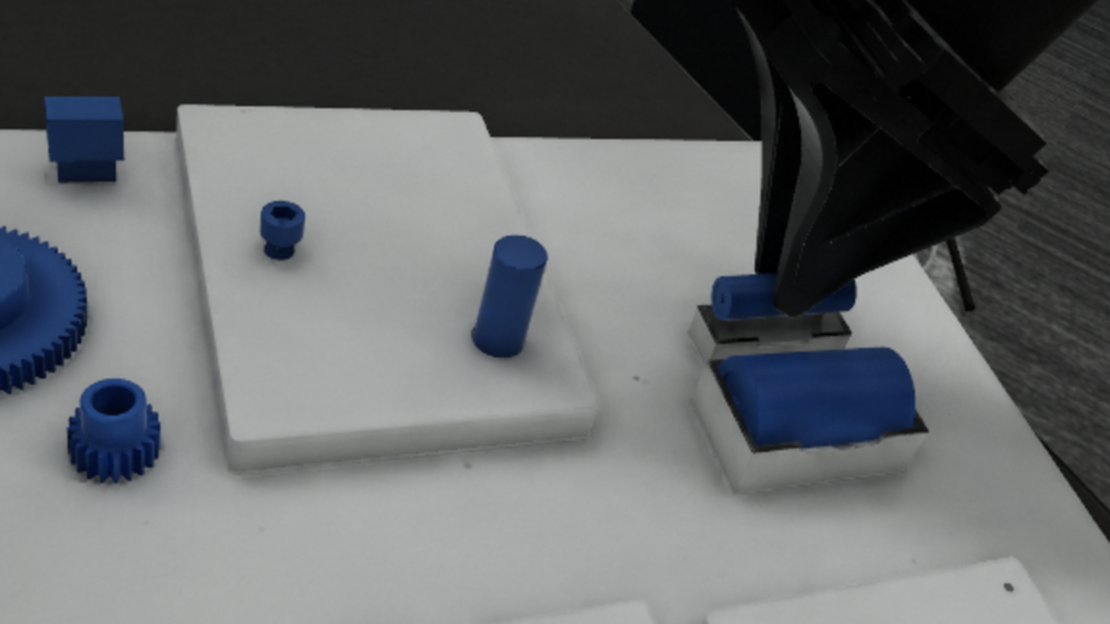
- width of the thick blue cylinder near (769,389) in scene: 30 mm
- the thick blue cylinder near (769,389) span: 59 mm
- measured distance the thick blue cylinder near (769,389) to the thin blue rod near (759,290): 47 mm
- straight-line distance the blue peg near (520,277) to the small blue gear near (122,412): 112 mm
